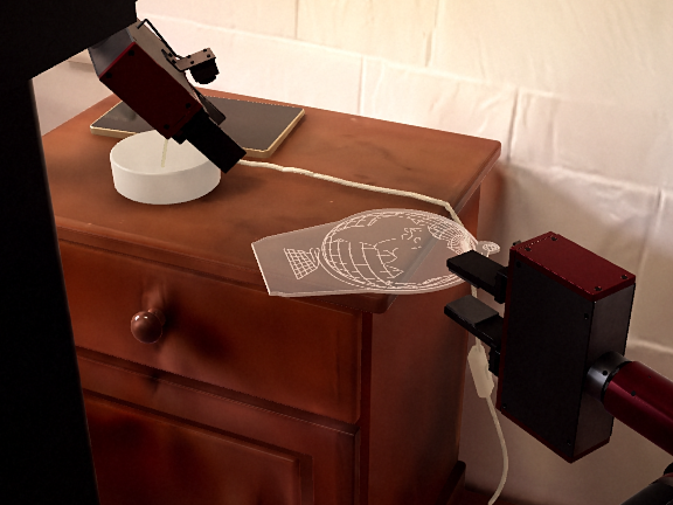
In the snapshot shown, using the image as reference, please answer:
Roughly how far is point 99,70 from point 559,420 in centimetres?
47.4

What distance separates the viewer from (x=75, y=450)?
2.232ft

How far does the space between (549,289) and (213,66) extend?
15.95 inches

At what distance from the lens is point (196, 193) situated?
1.014 metres

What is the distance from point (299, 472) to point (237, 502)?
8.8 cm

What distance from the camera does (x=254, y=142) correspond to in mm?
1109

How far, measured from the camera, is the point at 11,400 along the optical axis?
23.94 inches

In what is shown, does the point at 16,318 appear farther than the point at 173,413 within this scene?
No

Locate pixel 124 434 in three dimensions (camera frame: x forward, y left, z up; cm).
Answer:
(108.9, 21.5, -18.4)

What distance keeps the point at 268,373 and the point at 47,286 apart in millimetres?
369

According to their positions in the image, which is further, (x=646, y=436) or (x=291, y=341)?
(x=291, y=341)

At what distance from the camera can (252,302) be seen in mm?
928

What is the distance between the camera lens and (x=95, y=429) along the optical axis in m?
1.104

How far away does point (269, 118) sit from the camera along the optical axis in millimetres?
1161

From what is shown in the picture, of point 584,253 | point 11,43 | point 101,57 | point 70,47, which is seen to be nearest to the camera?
point 11,43

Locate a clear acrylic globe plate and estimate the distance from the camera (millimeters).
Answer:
(416, 250), 926 millimeters

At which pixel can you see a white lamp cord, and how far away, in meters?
(477, 366), 1.073 meters

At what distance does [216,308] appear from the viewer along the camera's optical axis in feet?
3.112

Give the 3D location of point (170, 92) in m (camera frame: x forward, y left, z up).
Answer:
(0.930, 0.143, 0.137)
